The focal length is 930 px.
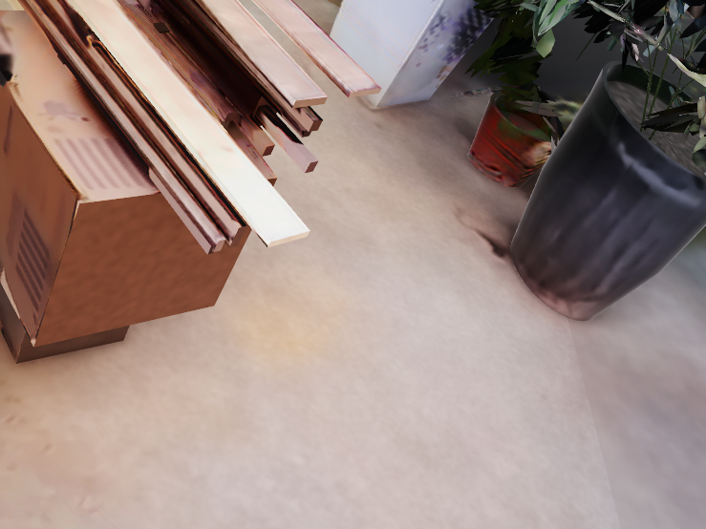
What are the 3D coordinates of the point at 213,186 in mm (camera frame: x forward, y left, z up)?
(1164, 176, 98)

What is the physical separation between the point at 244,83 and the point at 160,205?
9.24 inches

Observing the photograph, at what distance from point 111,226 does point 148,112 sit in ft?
0.524

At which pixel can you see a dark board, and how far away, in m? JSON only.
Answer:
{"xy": [203, 27], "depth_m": 1.349}

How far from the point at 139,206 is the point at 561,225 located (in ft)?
4.131

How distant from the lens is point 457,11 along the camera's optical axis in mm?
2469

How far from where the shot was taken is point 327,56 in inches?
51.00

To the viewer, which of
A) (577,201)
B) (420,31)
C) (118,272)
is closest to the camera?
(118,272)

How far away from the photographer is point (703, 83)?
1810 millimetres

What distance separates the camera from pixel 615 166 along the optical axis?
210.4cm

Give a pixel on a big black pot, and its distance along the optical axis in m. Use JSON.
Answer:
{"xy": [635, 145], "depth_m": 2.063}

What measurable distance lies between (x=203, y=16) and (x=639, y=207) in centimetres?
115.9

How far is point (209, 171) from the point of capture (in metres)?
1.189

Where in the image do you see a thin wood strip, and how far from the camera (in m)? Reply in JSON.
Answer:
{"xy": [196, 228], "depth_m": 1.151}

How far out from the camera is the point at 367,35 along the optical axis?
100.97 inches

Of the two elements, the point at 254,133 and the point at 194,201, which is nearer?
the point at 194,201

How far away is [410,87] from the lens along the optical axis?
2653mm

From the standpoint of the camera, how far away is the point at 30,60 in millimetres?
1301

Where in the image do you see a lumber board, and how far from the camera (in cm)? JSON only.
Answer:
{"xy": [288, 74], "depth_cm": 117.1}

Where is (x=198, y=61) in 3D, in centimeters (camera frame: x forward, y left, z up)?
(138.7, 23.3, 30.6)

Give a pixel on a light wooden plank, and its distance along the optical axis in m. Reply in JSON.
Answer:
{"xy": [244, 177], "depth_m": 1.201}
